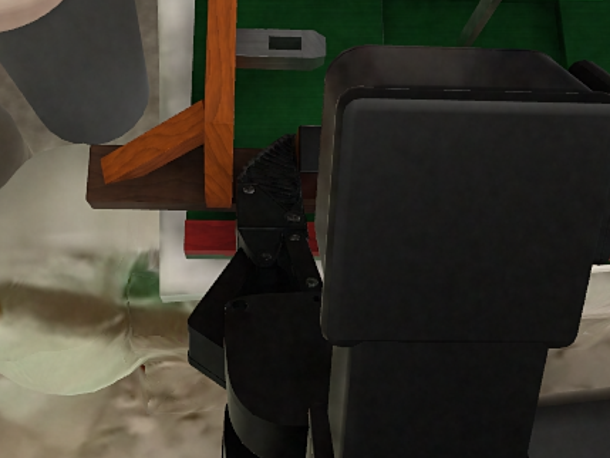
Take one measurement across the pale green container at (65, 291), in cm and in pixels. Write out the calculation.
Actual size ≈ 29.2 cm
Edges: (65, 145), (65, 395)
Size in the image = 395 − 145 = 250 px
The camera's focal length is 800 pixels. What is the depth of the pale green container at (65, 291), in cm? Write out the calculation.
Depth = focal length × actual size ÷ size in the image = 800 × 29.2 ÷ 250 = 93.4 cm
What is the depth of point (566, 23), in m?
0.41
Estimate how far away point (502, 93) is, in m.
0.12
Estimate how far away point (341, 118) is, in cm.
11.6
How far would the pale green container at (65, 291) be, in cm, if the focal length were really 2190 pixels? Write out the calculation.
Depth = focal length × actual size ÷ size in the image = 2190 × 29.2 ÷ 250 = 255.8 cm
